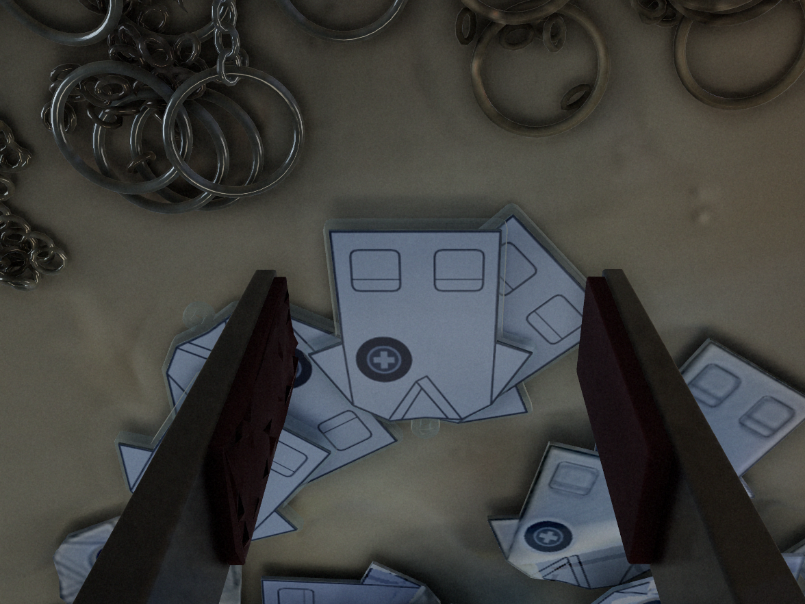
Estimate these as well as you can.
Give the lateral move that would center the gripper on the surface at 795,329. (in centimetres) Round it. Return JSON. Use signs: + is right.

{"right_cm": 8}

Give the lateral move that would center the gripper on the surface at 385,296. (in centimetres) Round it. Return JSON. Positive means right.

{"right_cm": -1}

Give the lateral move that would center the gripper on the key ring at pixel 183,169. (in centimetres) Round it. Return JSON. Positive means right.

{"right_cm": -5}

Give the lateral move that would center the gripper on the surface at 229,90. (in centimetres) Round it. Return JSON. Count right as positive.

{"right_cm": -4}

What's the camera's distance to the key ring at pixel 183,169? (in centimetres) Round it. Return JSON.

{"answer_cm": 14}

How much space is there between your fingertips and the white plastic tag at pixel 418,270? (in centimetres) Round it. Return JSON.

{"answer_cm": 2}

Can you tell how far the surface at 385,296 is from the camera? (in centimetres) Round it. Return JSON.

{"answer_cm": 15}

